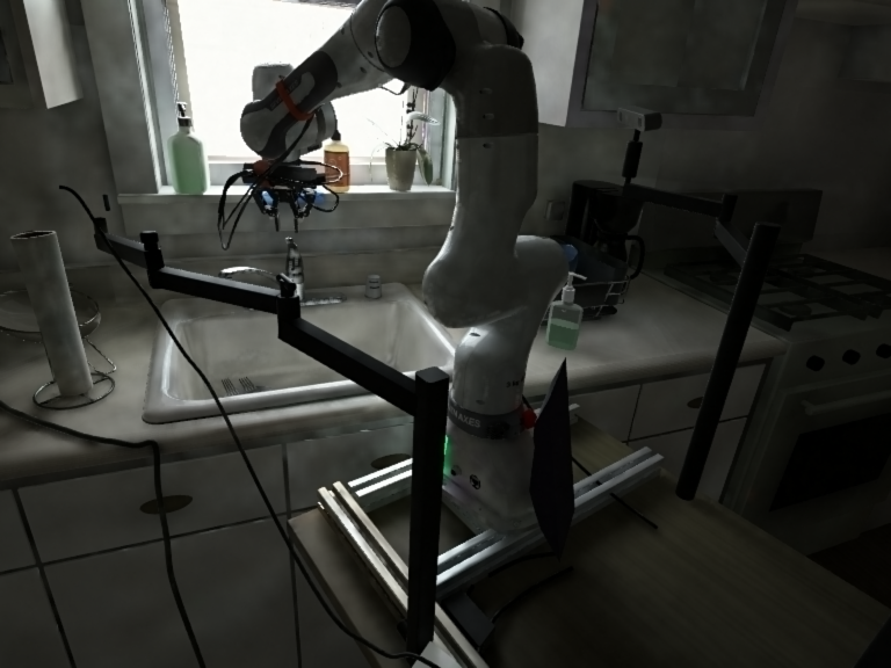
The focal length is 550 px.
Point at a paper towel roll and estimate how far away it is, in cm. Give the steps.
Location: (45, 269)
Edge pixels: (31, 230), (83, 393)
Apparent size = √((83 − 31)² + (393 − 230)²) = 171 px
Actual size ≈ 28.5 cm
Distance from the camera = focal length × actual size ÷ apparent size = 550 × 28.5 ÷ 171 = 91.7 cm
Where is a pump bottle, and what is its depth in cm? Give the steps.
Location: (559, 327)
Edge pixels: (560, 347), (567, 301)
Apparent size = √((567 − 560)² + (347 − 301)²) = 47 px
Actual size ≈ 11.1 cm
Distance from the camera = focal length × actual size ÷ apparent size = 550 × 11.1 ÷ 47 = 129.9 cm
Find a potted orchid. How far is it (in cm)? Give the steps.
Location: (397, 181)
Edge pixels: (398, 191), (409, 102)
Apparent size = √((409 − 398)² + (191 − 102)²) = 90 px
Actual size ≈ 22.7 cm
Distance from the camera = focal length × actual size ÷ apparent size = 550 × 22.7 ÷ 90 = 138.7 cm
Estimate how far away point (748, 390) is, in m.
1.441
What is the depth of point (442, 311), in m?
0.710
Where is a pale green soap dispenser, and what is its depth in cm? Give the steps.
Location: (188, 173)
Edge pixels: (183, 126), (193, 194)
Apparent size = √((193 − 183)² + (194 − 126)²) = 69 px
Actual size ≈ 15.1 cm
Distance from the camera = focal length × actual size ÷ apparent size = 550 × 15.1 ÷ 69 = 120.4 cm
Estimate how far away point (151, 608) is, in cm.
103.3
